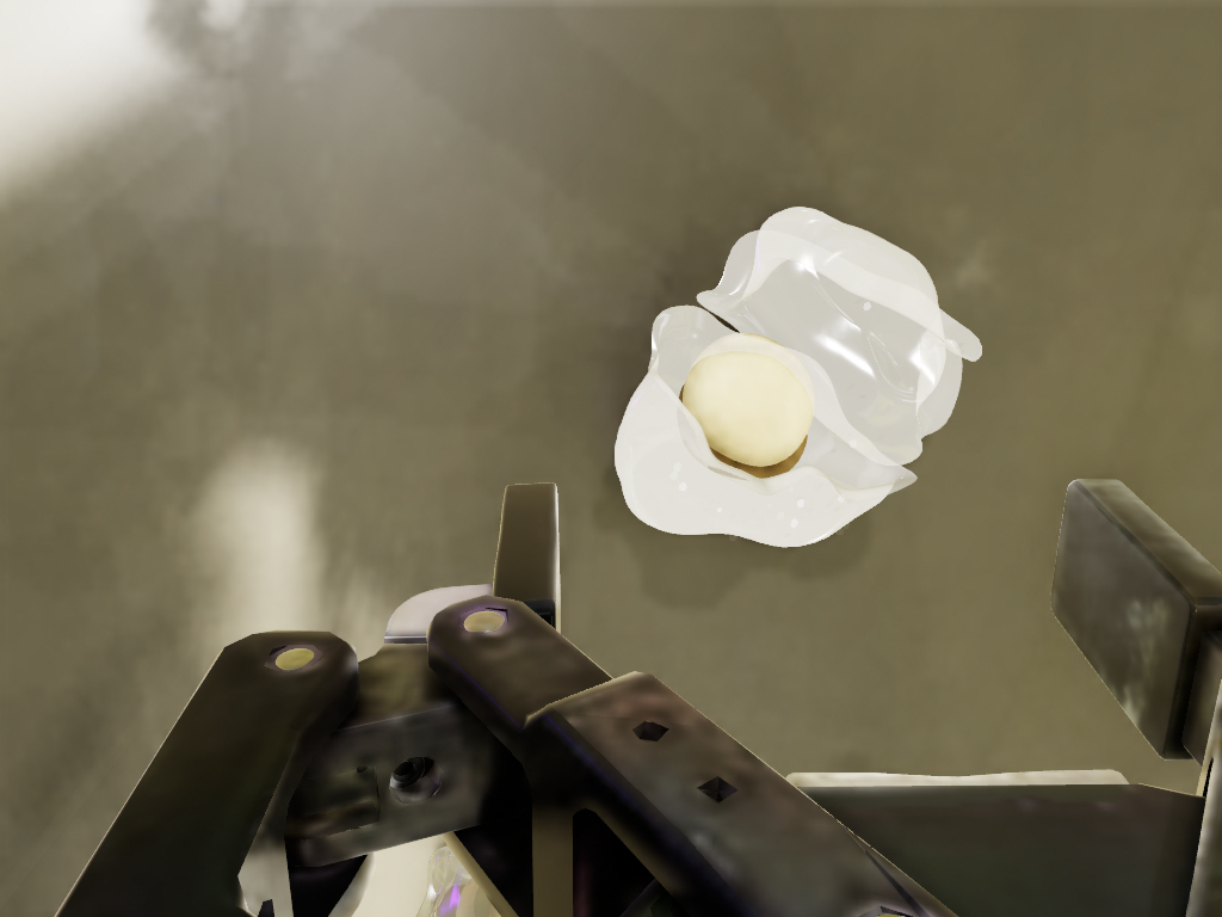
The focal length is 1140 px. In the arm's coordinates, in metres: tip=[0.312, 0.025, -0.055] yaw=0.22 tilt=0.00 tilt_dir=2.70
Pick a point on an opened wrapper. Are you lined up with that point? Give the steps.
Opened wrapper: pixel (886, 302)
Spot straight below the gripper: (768, 453)
Gap right in the image: about 0.017 m
Gap up in the image: about 0.027 m
Image right, in the arm's axes = (cos(yaw), sin(yaw)) = (cos(0.22), sin(0.22)) = (0.976, 0.218)
Image up, in the arm's axes = (-sin(yaw), cos(yaw)) = (-0.218, 0.976)
Move = gap right * image right + gap up * image up = 0.017 * (0.976, 0.218) + 0.027 * (-0.218, 0.976) = (0.011, 0.030) m
Target = tip + move = (0.312, 0.025) + (0.011, 0.030) = (0.323, 0.055) m
Distance to move = sqrt(0.011^2 + 0.030^2) = 0.032 m
Lined up (within 0.02 m)? 0.032 >= 0.02, so no
